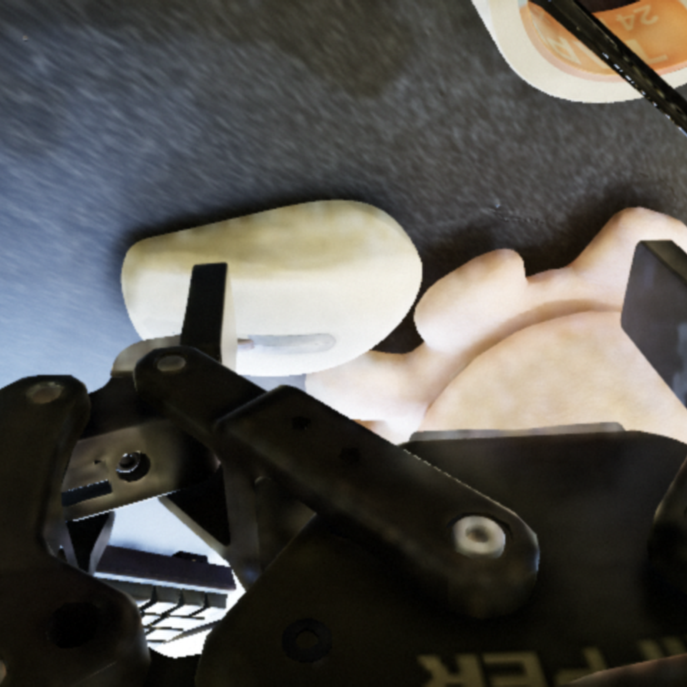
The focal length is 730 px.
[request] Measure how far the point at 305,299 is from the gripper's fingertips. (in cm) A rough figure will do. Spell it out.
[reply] Five centimetres.
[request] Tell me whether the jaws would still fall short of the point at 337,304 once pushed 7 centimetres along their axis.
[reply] No.
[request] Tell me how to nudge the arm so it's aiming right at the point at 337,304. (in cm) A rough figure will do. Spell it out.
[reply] Two centimetres left, three centimetres down.
